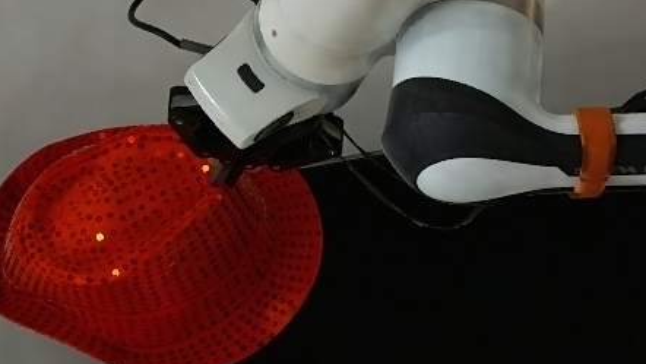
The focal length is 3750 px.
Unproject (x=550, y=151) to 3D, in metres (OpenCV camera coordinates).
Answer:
(0.145, -0.020, 2.395)

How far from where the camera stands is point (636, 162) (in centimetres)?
241.0

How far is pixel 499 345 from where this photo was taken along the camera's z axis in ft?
9.884

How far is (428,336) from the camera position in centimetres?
296.0

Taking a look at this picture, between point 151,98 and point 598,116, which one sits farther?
point 151,98

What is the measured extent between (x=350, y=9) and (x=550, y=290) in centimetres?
69.0

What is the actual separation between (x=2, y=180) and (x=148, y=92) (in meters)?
0.150

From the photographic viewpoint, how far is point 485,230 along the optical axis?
2974mm

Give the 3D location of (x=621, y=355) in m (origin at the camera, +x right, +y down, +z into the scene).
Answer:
(0.248, 0.144, 3.107)

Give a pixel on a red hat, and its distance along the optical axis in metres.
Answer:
[81, 269], 2.663 metres

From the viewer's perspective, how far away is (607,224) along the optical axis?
306.1 cm

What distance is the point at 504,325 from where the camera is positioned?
3.012 meters

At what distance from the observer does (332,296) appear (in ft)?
9.465

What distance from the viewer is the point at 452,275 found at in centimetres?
296.2

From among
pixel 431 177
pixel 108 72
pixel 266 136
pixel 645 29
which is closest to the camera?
pixel 431 177

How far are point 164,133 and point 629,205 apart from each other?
52.2 centimetres

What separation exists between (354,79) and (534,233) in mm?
559

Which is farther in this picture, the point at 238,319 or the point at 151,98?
the point at 151,98
